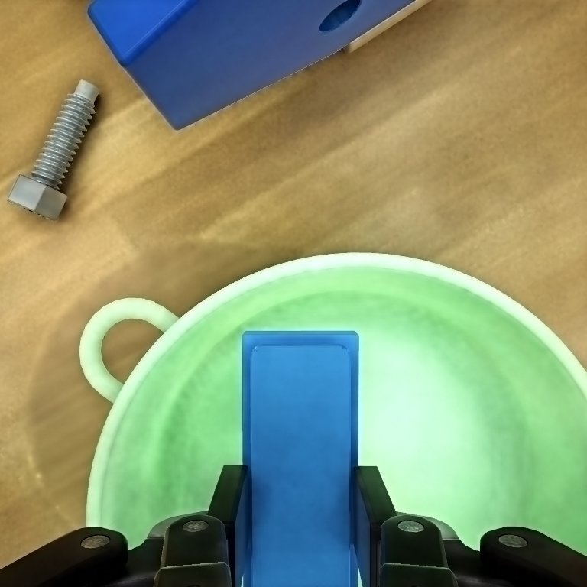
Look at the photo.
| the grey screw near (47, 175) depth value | 20.5 centimetres |
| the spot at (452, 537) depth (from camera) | 12.3 centimetres |
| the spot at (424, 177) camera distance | 21.6 centimetres |
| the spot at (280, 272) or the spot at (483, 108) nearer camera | the spot at (280, 272) |
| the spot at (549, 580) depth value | 9.8 centimetres |
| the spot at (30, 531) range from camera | 22.1 centimetres |
